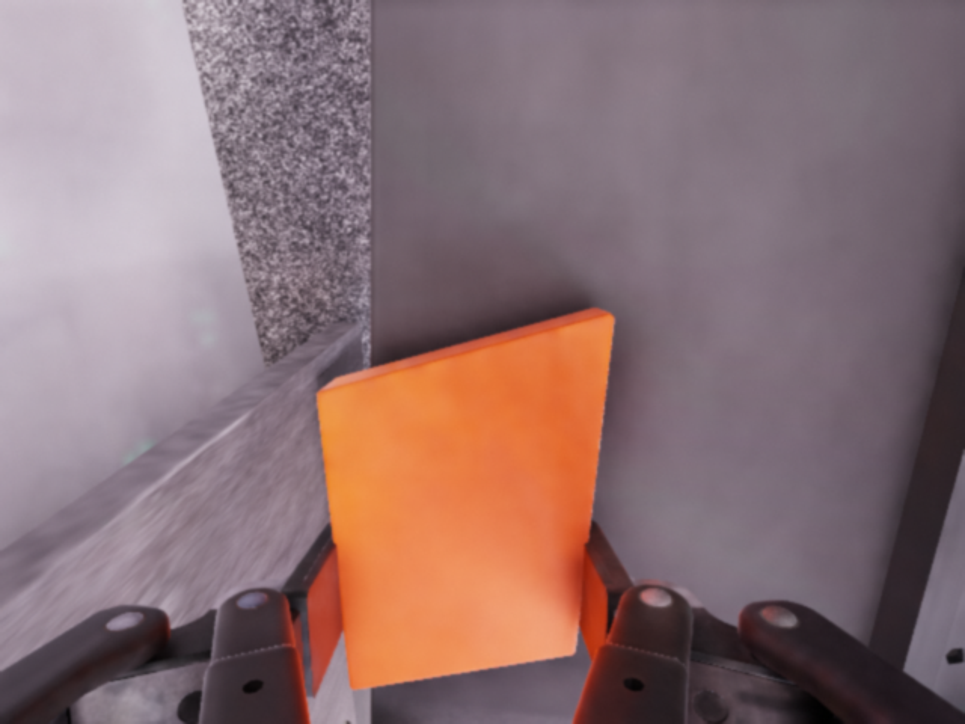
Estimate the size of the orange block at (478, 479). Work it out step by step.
True size ≈ 7.7 cm
Edges: (463, 342), (500, 666)
Size in the image = sqrt((500 - 463)^2 + (666 - 342)^2) = 326 px
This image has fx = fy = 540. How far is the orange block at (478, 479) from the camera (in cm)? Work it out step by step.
Distance from the camera = focal length * true size / size in the image = 540 * 7.7 / 326 = 12.8 cm
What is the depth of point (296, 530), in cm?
63.4
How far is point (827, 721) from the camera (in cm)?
8.0
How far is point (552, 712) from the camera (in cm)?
16.2
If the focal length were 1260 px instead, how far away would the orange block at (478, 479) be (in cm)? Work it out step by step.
Distance from the camera = focal length * true size / size in the image = 1260 * 7.7 / 326 = 29.8 cm
